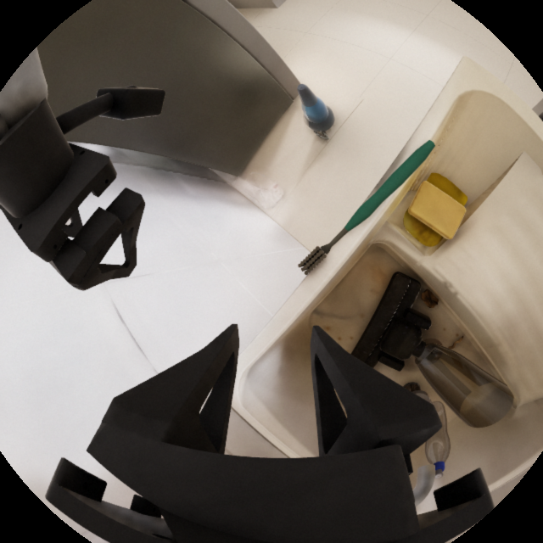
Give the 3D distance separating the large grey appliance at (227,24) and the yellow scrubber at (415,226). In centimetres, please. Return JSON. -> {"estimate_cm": 90.1}
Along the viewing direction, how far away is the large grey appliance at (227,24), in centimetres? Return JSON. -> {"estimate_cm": 42.9}
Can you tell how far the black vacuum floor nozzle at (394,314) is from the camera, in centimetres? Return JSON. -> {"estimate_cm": 40.7}
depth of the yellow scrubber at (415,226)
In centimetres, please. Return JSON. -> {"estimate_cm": 25.3}
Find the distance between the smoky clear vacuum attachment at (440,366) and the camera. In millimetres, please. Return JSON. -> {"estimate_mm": 321}
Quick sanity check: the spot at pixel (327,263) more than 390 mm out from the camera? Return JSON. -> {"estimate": false}
